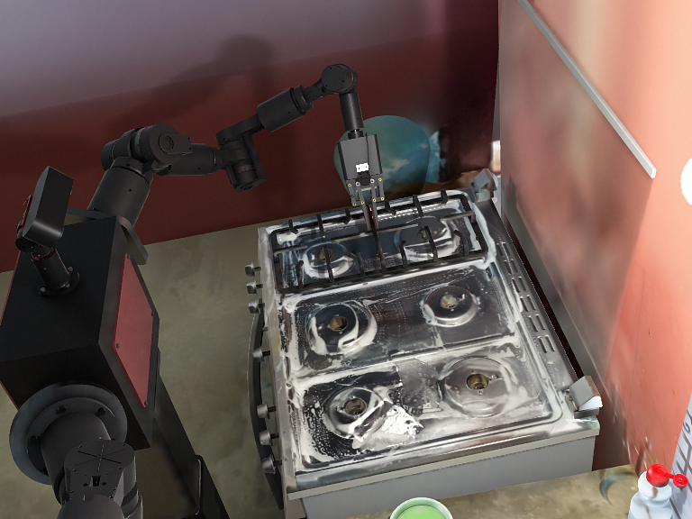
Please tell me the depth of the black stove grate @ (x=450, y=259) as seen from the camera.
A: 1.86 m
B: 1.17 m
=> A
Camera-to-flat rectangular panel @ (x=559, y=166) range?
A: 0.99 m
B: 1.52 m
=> B
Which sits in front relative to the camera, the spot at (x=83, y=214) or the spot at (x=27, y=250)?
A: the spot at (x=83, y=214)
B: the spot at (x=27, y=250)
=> B
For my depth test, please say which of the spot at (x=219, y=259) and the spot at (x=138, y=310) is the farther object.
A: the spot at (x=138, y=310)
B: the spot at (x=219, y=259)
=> B
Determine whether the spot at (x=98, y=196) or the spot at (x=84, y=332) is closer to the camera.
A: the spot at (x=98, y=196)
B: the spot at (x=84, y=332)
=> B
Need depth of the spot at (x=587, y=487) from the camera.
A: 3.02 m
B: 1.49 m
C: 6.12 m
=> B
